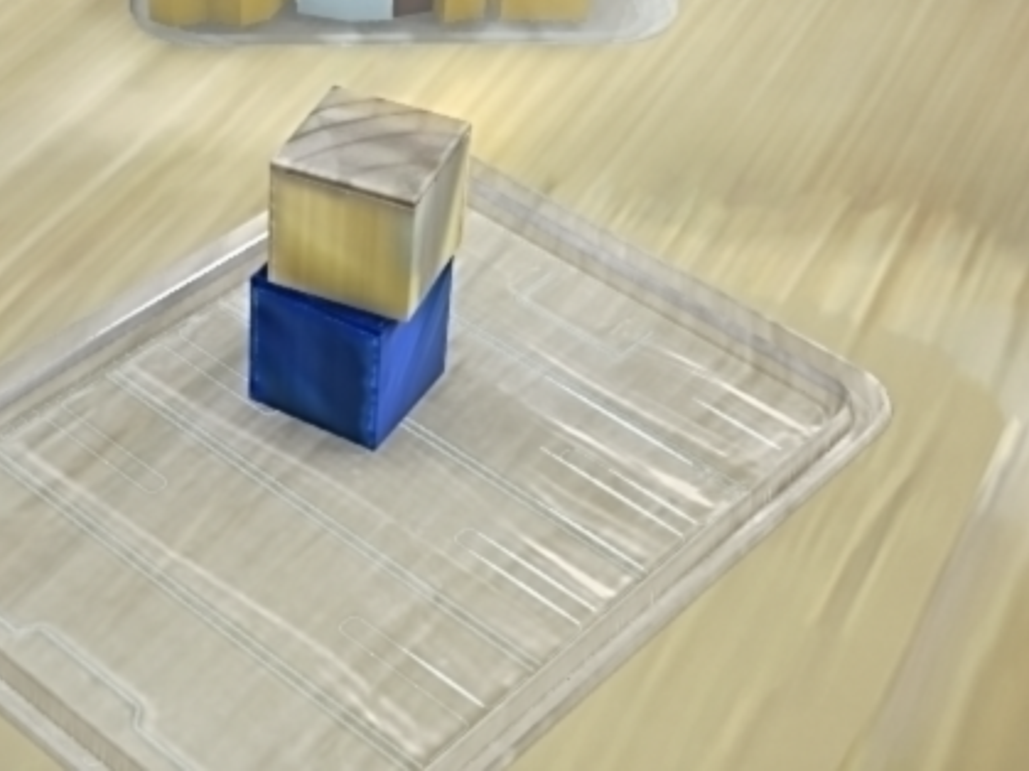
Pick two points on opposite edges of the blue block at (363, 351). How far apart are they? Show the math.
Actual size ≈ 7.0 cm
Edge pixels: (248, 347), (446, 354)
Apparent size = sqrt((446 - 248)^2 + (354 - 347)^2) = 198 px
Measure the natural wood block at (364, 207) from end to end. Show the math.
Actual size ≈ 6.8 cm
Edge pixels: (339, 301), (393, 100)
Apparent size = sqrt((393 - 339)^2 + (301 - 100)^2) = 208 px
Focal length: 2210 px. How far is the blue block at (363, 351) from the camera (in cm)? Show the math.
Distance from the camera = focal length * actual size / apparent size = 2210 * 7.0 / 198 = 78.1 cm
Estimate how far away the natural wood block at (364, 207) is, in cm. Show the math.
Distance from the camera = focal length * actual size / apparent size = 2210 * 6.8 / 208 = 72.2 cm
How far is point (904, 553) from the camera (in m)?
0.717
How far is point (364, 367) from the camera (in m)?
0.715
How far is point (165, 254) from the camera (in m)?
0.821
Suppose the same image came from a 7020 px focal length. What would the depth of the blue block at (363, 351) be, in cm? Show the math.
Distance from the camera = focal length * actual size / apparent size = 7020 * 7.0 / 198 = 248.2 cm
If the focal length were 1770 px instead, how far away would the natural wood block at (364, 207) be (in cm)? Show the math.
Distance from the camera = focal length * actual size / apparent size = 1770 * 6.8 / 208 = 57.9 cm
